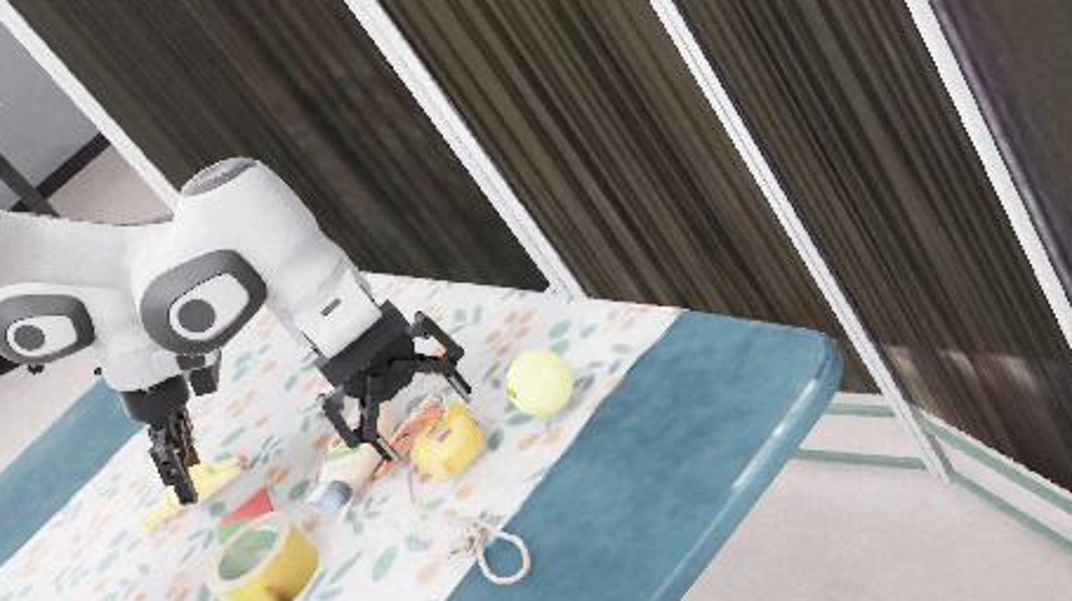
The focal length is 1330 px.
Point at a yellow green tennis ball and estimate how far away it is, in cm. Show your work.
Pixel: (543, 373)
Opposite edges: (507, 381), (572, 381)
Span in pixels = 572 - 507 = 65 px
Actual span ~ 6.5 cm
Depth = focal length * actual span / span in pixels = 1330 * 6.5 / 65 = 133.0 cm
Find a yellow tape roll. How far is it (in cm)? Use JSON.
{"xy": [267, 578], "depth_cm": 131.8}
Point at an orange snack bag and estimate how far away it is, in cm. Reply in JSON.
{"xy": [439, 406], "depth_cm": 138.5}
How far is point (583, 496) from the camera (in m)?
1.214
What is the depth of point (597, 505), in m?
1.193
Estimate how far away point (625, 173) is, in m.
1.909
